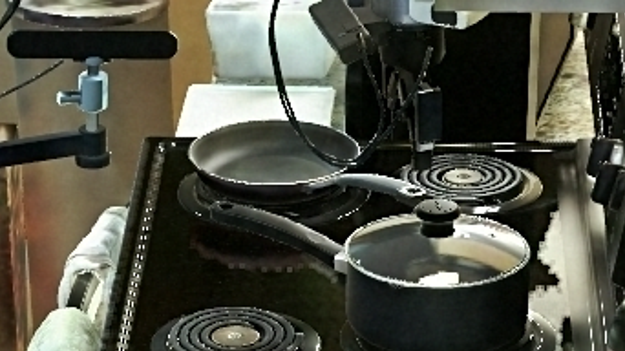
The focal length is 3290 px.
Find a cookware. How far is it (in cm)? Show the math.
Position in the image: (476, 258)
Edges: (345, 243), (526, 243)
Size in pixels = 526 - 345 = 181 px
Actual size ~ 20.2 cm
Depth = focal length * actual size / size in pixels = 3290 * 20.2 / 181 = 367.2 cm
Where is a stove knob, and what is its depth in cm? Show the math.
Position in the image: (616, 183)
Edges: (603, 205), (616, 164)
Size in pixels = sqrt((616 - 603)**2 + (205 - 164)**2) = 43 px
Actual size ~ 4.7 cm
Depth = focal length * actual size / size in pixels = 3290 * 4.7 / 43 = 359.6 cm
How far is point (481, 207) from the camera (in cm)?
403.2
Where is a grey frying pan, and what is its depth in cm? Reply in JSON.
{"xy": [238, 165], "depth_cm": 411.9}
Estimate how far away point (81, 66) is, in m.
5.463
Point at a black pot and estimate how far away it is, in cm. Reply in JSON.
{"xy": [470, 322], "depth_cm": 359.2}
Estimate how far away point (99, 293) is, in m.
4.234
